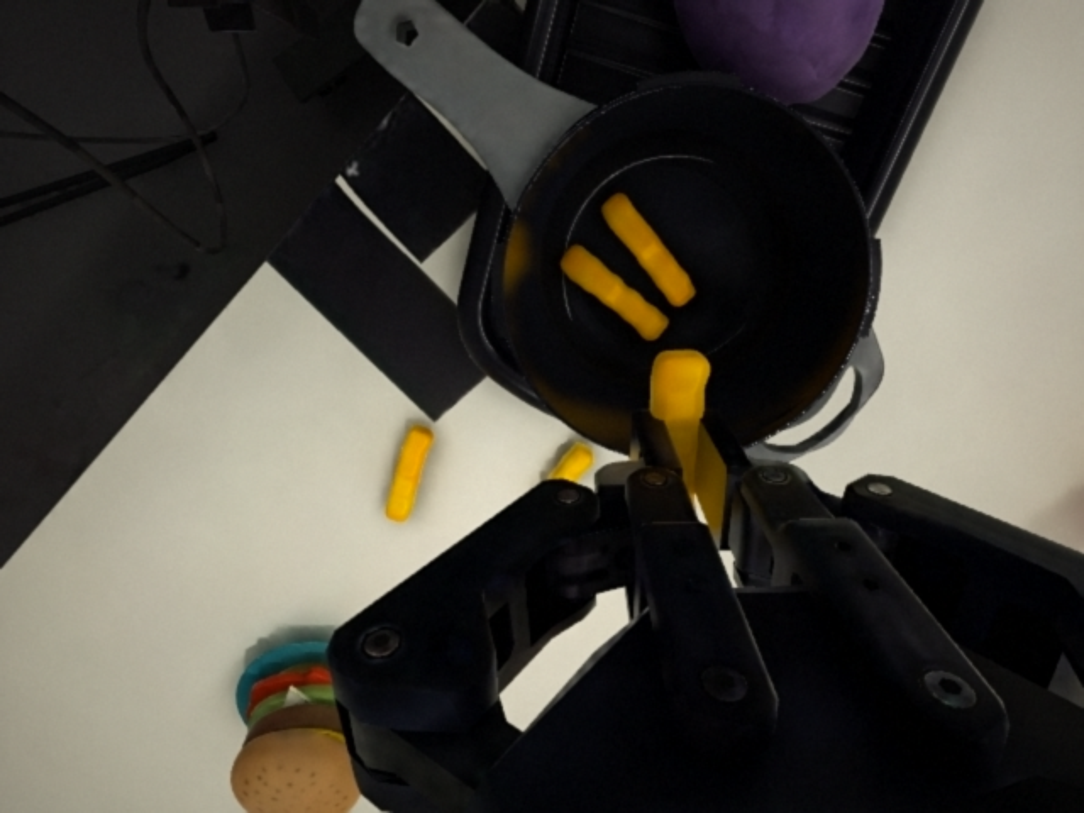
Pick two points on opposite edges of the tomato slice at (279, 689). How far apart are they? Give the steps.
Real span: about 4.8 cm
Opposite edges: (248, 704), (323, 669)
Span in pixels = sqrt((323 - 248)^2 + (704 - 669)^2) = 83 px
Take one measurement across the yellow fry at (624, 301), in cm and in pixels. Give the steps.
Real span: about 5.3 cm
Opposite edges: (565, 254), (662, 331)
Span in pixels = sqrt((662 - 565)^2 + (331 - 254)^2) = 124 px
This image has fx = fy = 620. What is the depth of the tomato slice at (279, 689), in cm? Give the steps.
Distance = focal length * real span / span in pixels = 620 * 4.8 / 83 = 35.9 cm
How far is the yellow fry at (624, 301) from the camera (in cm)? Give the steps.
Distance = focal length * real span / span in pixels = 620 * 5.3 / 124 = 26.5 cm
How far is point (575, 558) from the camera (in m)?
0.121
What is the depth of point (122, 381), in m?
1.145
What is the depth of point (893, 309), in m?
0.284
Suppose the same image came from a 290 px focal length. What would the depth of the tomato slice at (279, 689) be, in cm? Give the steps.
Distance = focal length * real span / span in pixels = 290 * 4.8 / 83 = 16.8 cm
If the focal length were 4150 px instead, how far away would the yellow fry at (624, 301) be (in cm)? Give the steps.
Distance = focal length * real span / span in pixels = 4150 * 5.3 / 124 = 177.4 cm
